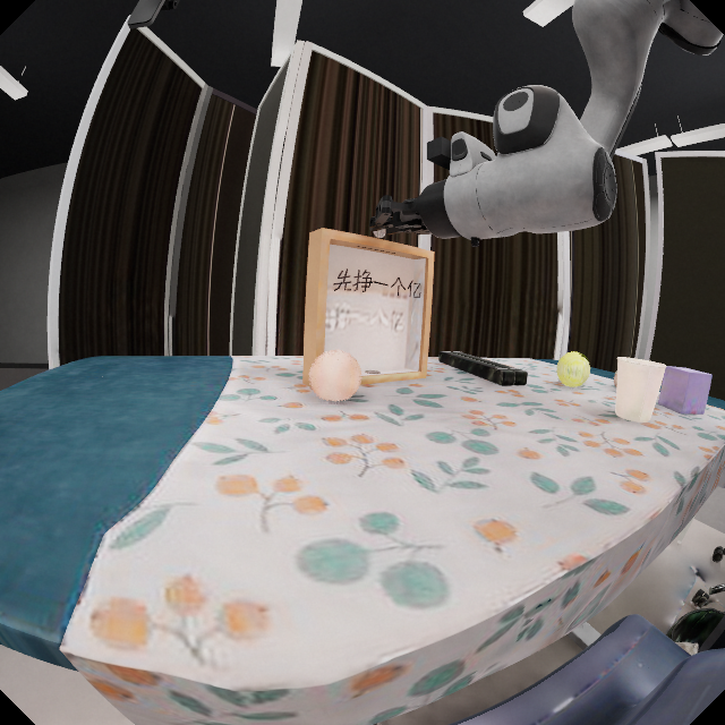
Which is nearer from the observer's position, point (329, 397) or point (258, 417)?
point (258, 417)

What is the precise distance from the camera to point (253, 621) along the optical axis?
9.5 cm

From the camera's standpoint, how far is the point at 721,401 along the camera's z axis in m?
0.45

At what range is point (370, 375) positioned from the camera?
1.707ft

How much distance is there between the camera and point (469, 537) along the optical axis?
0.509 feet

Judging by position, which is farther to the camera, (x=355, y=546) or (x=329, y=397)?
(x=329, y=397)

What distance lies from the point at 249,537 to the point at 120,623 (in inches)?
3.14

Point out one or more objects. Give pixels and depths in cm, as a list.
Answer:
- yellow green tennis ball (579,370): 53.2 cm
- black folded stand (479,367): 61.4 cm
- white cup (640,404): 33.3 cm
- pale peach ball (341,376): 39.0 cm
- purple cube (675,387): 38.7 cm

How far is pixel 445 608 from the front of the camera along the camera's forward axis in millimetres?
107

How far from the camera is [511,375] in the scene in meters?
0.54

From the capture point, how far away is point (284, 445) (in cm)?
26.6

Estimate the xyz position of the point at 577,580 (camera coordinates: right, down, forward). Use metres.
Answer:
(0.113, 0.115, 0.126)

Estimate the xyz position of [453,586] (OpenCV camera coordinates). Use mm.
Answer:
(40, 97, 120)

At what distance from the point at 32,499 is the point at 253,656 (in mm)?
172

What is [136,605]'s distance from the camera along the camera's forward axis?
86 millimetres

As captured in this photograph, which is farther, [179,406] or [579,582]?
[179,406]

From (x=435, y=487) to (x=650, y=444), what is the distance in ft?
0.89

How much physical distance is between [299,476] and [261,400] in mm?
194
